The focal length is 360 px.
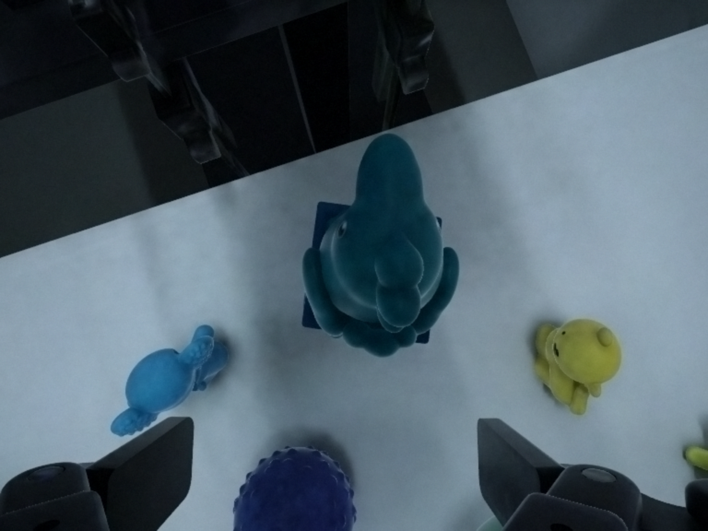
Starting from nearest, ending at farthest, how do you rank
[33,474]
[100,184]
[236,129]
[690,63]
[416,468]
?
[33,474] → [416,468] → [690,63] → [236,129] → [100,184]

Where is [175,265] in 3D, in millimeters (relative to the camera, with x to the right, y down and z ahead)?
(-155, 0, 317)

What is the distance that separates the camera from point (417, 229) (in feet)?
0.310

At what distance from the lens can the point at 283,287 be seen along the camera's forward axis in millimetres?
315

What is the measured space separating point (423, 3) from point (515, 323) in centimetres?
25.8

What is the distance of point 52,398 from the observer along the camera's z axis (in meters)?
0.306

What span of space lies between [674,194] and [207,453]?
46.1 cm

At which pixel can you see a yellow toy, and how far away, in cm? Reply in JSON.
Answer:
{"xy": [566, 361], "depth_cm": 24.8}

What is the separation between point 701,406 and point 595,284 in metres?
0.130

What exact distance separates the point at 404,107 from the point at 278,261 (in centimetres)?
57.2

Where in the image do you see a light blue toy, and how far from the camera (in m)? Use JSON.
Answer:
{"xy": [157, 383], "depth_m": 0.221}

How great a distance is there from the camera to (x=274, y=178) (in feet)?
1.065

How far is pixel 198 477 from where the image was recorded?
0.299 metres

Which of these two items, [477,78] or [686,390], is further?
[477,78]

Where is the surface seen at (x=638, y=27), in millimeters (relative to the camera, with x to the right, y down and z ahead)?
(526, -441, 675)

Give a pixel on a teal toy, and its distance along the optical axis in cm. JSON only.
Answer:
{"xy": [394, 256], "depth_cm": 8.5}

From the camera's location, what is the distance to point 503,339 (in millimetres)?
311

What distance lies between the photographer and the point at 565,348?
248 mm

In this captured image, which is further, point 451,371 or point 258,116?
point 258,116

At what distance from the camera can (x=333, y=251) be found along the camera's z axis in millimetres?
107
